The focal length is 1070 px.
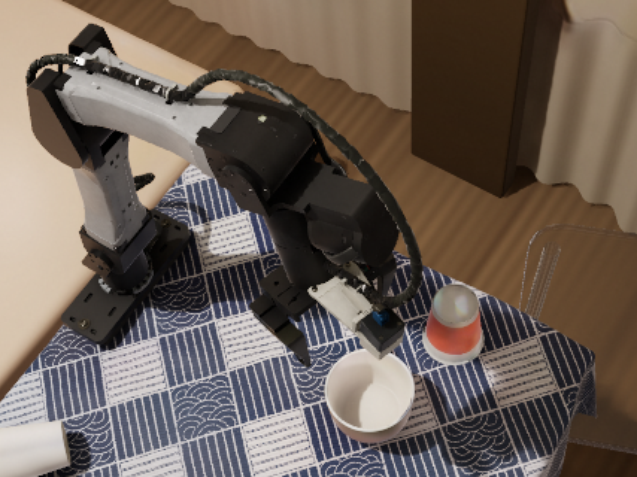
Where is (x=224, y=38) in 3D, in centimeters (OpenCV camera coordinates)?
(-23.2, -49.6, 265.3)

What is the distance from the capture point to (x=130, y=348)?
137.6cm

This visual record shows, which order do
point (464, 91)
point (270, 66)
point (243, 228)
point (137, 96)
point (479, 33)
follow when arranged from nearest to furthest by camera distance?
point (137, 96), point (243, 228), point (479, 33), point (464, 91), point (270, 66)

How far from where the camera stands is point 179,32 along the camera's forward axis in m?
2.674

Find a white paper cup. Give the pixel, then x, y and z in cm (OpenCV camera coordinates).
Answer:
(14, 449), at (-35.4, 24.6, 124.5)

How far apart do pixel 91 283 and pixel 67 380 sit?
0.428ft

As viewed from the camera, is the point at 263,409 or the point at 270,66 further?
the point at 270,66

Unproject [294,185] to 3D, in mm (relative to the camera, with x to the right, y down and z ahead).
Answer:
(-21, -46, 924)

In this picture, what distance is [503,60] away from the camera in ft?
6.498

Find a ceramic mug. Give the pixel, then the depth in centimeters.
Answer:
[358,389], 131.8 centimeters

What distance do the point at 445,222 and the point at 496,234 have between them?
0.111 meters

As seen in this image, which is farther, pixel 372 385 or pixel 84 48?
pixel 372 385

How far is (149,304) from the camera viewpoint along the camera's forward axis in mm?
1407

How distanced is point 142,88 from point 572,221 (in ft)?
5.031

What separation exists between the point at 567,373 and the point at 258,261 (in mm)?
422

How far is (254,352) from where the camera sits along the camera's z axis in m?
1.355

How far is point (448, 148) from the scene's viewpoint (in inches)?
91.00

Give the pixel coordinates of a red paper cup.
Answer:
[448, 322]

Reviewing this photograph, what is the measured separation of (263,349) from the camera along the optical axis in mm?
1358

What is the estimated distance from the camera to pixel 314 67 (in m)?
2.581
